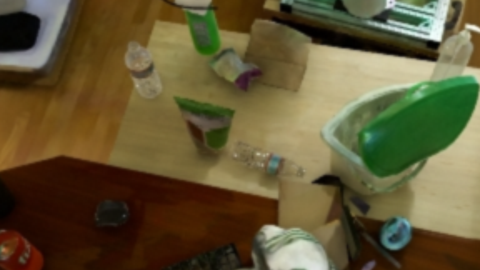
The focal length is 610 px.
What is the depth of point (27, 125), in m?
2.551
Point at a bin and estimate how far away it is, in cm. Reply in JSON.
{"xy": [440, 110], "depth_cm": 118.8}
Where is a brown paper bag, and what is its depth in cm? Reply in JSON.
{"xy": [277, 59], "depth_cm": 167.0}
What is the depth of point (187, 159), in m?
1.531
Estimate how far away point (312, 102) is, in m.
1.617
